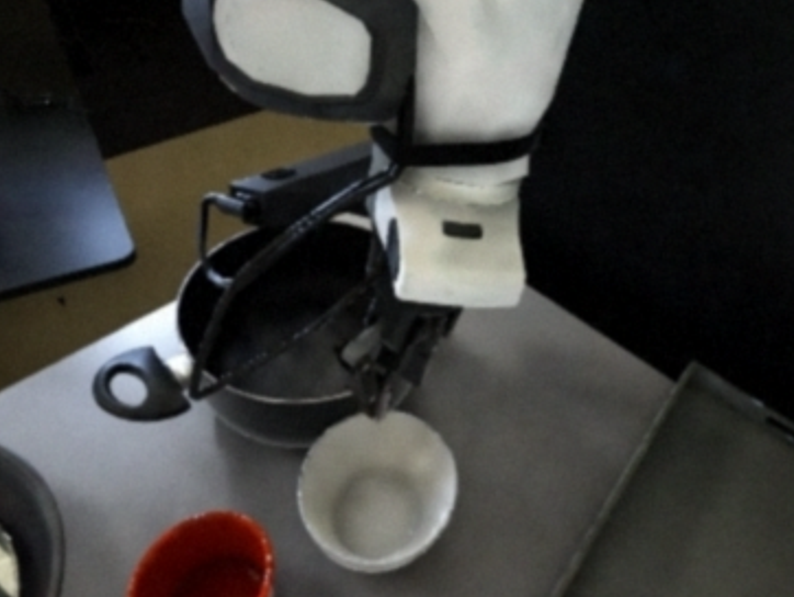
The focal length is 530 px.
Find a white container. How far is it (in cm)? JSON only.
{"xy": [384, 486], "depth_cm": 50.6}
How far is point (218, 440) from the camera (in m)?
0.517
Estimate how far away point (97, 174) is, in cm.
69.9
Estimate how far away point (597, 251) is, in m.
0.738
